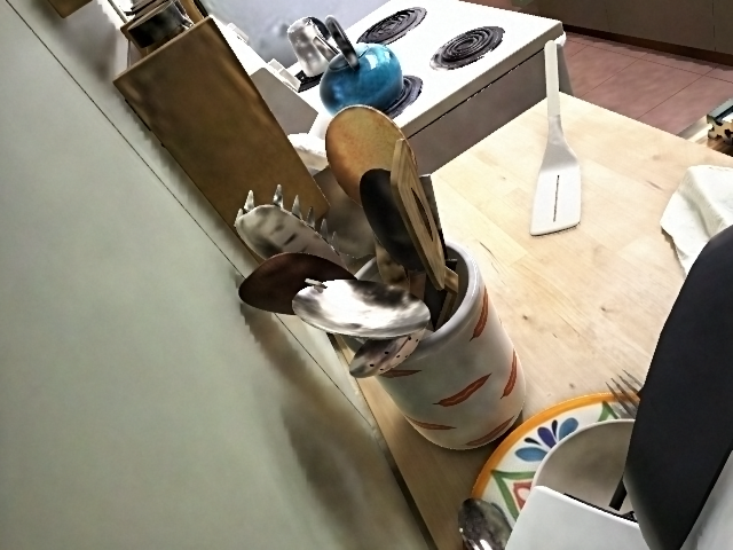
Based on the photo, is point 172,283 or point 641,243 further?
point 641,243

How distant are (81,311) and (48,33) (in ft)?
0.898

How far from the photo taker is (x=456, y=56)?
3.863 feet

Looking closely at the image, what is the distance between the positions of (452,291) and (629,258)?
0.283 m

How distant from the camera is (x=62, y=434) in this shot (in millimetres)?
137

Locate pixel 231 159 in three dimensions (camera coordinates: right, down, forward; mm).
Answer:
(-127, -109, 506)

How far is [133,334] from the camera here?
0.681 feet

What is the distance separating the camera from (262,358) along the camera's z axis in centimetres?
36.3

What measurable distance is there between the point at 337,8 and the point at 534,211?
128.5 centimetres

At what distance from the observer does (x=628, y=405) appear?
48.6 cm

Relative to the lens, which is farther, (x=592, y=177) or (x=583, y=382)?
(x=592, y=177)

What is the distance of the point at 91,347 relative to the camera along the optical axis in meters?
0.174

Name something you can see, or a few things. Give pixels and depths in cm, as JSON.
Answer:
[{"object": "pasta server", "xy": [267, 240], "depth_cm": 41.4}, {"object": "wooden spatula", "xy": [448, 282], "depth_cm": 45.3}, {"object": "metal ladle", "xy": [340, 300], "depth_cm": 35.0}, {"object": "blue kettle", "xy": [365, 83], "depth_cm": 109.8}]

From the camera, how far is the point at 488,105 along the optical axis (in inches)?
44.66

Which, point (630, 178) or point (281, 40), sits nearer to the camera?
point (630, 178)

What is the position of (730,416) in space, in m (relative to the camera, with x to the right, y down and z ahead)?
(0.075, 0.029, 0.110)

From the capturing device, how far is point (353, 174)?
0.480 metres

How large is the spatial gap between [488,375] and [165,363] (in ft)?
1.079
